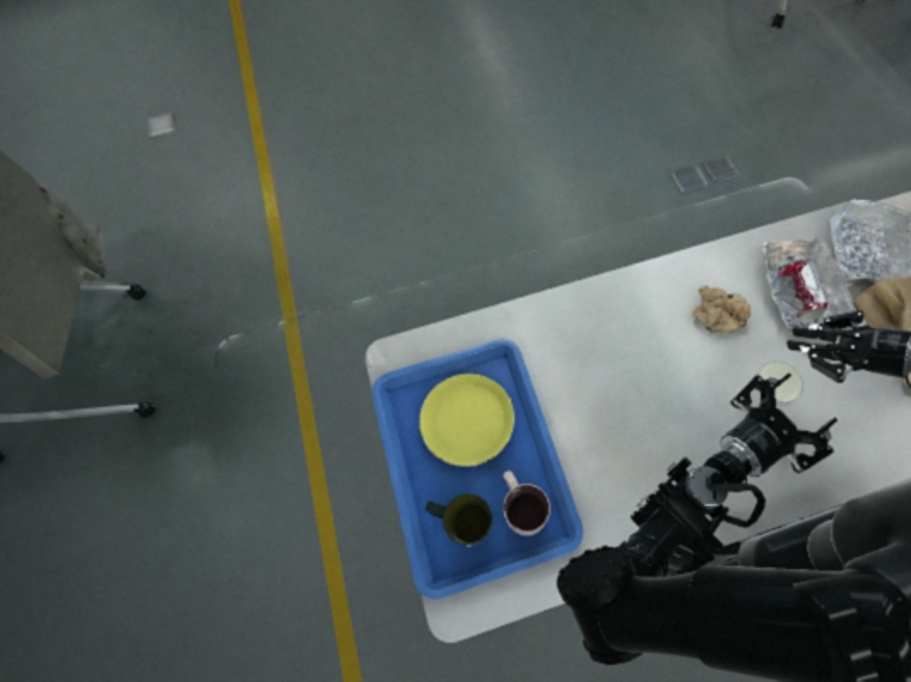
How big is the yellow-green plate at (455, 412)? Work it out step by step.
Physical span ≈ 18.4 cm
Edges: (420, 419), (514, 419)
Apparent span = 514 − 420 = 94 px
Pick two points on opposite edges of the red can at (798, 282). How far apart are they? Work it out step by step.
Physical span ≈ 12.6 cm
Edges: (790, 263), (815, 317)
Apparent span = √((815 − 790)² + (317 − 263)²) = 60 px
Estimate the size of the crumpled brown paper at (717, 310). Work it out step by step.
Physical span ≈ 10.0 cm
Edges: (697, 306), (746, 318)
Apparent span = √((746 − 697)² + (318 − 306)²) = 50 px
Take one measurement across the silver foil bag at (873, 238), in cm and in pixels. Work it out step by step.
Physical span ≈ 18.2 cm
Edges: (873, 202), (873, 283)
Apparent span = 283 − 202 = 81 px
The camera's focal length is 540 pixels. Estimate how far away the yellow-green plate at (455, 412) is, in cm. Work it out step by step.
Distance from the camera = focal length × physical span / apparent span = 540 × 18.4 / 94 = 105.7 cm
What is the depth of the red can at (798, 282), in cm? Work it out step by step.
Distance from the camera = focal length × physical span / apparent span = 540 × 12.6 / 60 = 113.4 cm
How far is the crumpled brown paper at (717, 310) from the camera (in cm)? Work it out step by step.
Distance from the camera = focal length × physical span / apparent span = 540 × 10.0 / 50 = 108.0 cm
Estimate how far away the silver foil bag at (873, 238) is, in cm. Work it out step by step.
Distance from the camera = focal length × physical span / apparent span = 540 × 18.2 / 81 = 121.3 cm
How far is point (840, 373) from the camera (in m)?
0.86
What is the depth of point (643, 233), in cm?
214.7
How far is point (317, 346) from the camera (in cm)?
197.8
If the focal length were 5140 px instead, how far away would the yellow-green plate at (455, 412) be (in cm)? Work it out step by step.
Distance from the camera = focal length × physical span / apparent span = 5140 × 18.4 / 94 = 1006.1 cm
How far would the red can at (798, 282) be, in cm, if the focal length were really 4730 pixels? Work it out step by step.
Distance from the camera = focal length × physical span / apparent span = 4730 × 12.6 / 60 = 993.3 cm
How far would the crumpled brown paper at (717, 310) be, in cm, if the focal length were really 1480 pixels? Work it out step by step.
Distance from the camera = focal length × physical span / apparent span = 1480 × 10.0 / 50 = 296.0 cm
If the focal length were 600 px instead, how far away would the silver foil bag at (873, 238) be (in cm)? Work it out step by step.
Distance from the camera = focal length × physical span / apparent span = 600 × 18.2 / 81 = 134.8 cm
